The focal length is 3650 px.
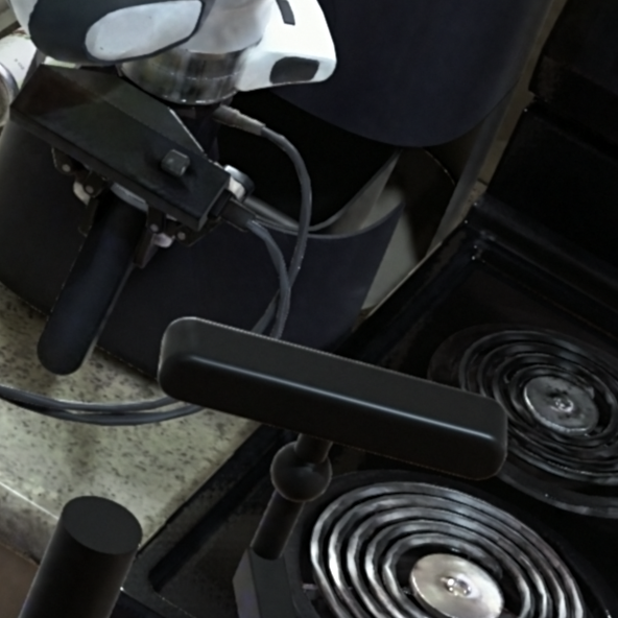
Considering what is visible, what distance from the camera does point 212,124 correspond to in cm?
218.0

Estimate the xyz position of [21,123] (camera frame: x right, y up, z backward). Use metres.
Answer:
(-0.167, 0.108, -2.120)

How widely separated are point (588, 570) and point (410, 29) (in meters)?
0.372

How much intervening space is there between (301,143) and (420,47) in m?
0.172

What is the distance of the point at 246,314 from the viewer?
234.1 cm

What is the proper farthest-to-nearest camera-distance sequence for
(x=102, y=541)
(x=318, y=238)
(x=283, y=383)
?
(x=318, y=238)
(x=283, y=383)
(x=102, y=541)

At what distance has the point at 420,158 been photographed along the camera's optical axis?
270.1 centimetres

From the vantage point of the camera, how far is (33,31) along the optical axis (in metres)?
2.019

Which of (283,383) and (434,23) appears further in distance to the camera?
(434,23)

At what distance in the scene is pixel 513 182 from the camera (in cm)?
257.1

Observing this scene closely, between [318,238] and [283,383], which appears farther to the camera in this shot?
[318,238]

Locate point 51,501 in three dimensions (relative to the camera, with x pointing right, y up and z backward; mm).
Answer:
(-159, -119, -2265)

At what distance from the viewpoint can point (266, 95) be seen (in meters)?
2.523

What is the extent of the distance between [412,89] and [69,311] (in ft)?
0.927

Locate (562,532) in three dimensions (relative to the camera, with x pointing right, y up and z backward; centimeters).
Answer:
(16.2, -14.3, -233.7)

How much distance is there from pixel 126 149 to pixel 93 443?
11.19 inches

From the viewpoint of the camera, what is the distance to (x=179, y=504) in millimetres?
2305

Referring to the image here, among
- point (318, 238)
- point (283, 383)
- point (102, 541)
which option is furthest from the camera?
point (318, 238)

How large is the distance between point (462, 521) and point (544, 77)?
1.225 ft

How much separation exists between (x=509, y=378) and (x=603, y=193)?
0.156 meters

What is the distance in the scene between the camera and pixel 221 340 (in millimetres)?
1749

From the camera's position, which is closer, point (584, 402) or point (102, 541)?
point (102, 541)

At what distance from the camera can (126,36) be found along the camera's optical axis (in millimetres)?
2026
